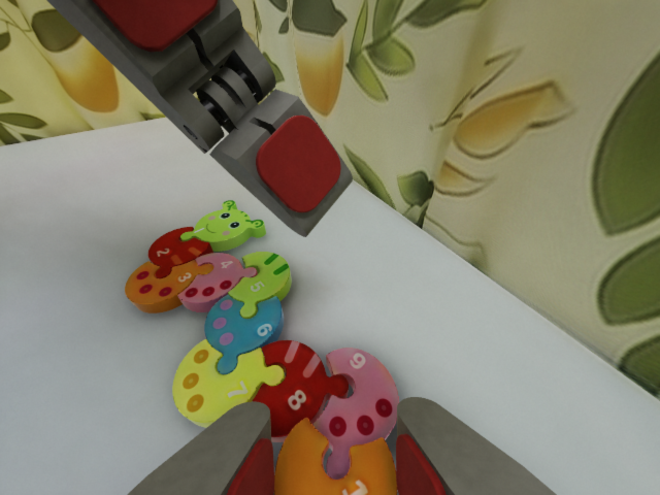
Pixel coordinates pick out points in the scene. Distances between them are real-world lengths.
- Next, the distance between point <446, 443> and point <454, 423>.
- 12 millimetres
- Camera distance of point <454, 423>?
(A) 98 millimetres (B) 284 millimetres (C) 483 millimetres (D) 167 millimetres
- A
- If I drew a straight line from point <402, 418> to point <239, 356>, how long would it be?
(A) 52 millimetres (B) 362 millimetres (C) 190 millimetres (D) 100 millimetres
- D
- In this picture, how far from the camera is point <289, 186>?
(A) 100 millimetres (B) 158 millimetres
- A
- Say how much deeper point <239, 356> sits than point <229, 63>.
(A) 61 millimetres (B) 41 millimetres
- A
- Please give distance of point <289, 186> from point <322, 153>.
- 20 millimetres
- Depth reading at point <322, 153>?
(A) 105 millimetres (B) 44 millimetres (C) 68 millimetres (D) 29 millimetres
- A
